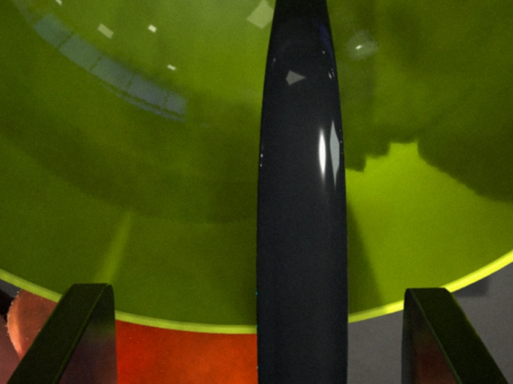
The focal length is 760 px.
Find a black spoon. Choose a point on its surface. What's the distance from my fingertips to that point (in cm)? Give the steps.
Where the fingertips would meet: pixel (259, 342), depth ≈ 12.1 cm
Black spoon: pixel (308, 337), depth ≈ 17.5 cm
Ahead = object depth - fingertip depth = 17.5 - 12.1 = 5.4 cm
Right of the fingertips ≈ 1.2 cm
Down from the fingertips ≈ 1.1 cm
Distance = √(ahead² + right² + down²) = √(5.4² + 1.2² + 1.1²) = 5.6 cm
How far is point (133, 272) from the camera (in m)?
0.189
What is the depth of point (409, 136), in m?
0.208
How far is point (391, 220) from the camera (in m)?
0.196
